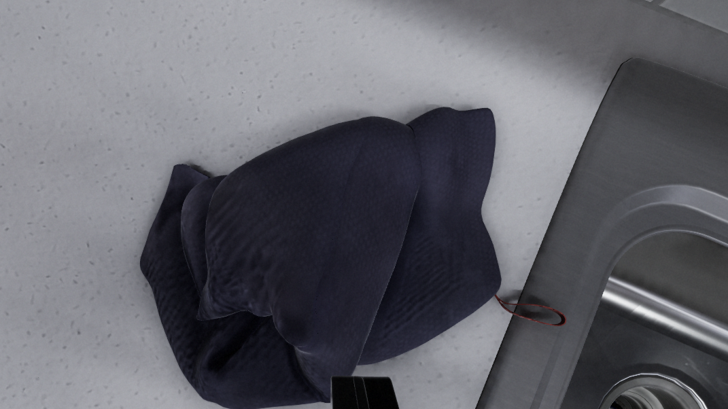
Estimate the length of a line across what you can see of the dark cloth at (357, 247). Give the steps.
Real size ≈ 20.7 cm
Edges: (158, 315), (483, 206)
Size in pixels = √((483 − 158)² + (315 − 206)²) = 343 px
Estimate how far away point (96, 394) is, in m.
0.237
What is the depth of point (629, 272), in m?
0.346
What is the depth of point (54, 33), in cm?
25.9
